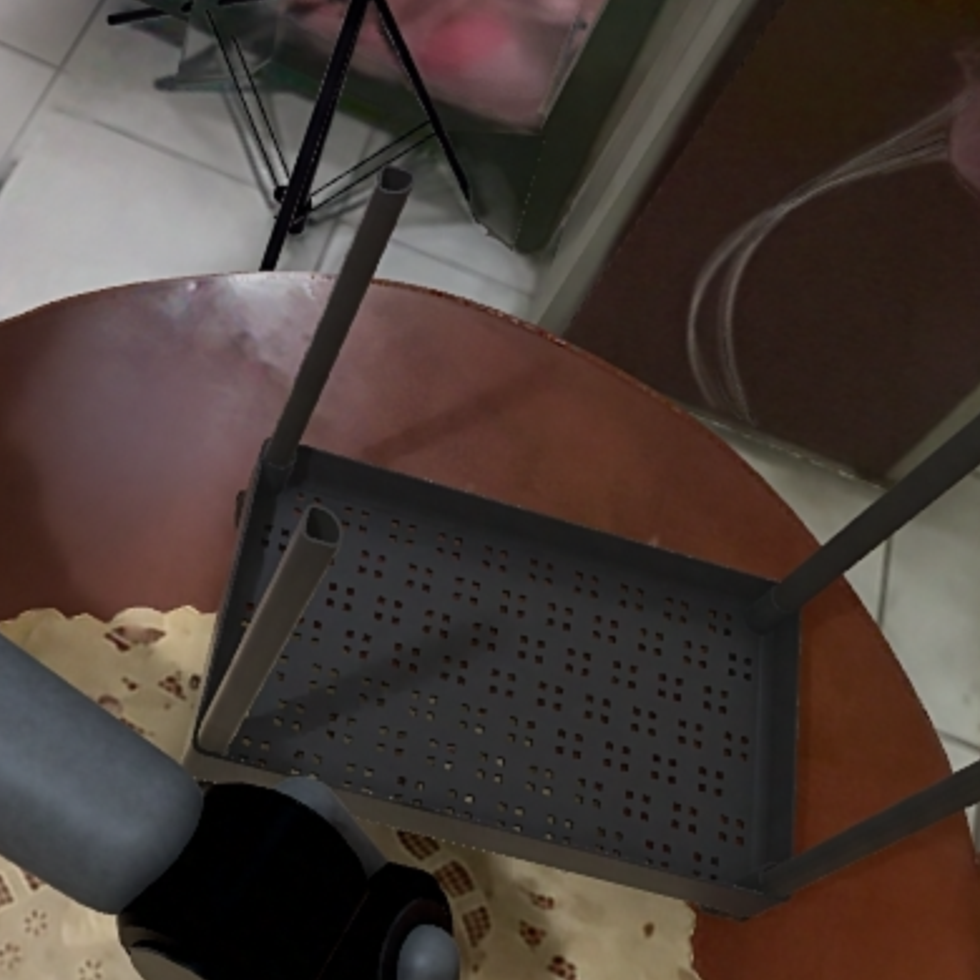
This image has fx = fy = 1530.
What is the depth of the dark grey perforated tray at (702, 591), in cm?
74.3
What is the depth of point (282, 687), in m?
0.706
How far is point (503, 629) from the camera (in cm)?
75.0
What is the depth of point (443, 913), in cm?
52.7
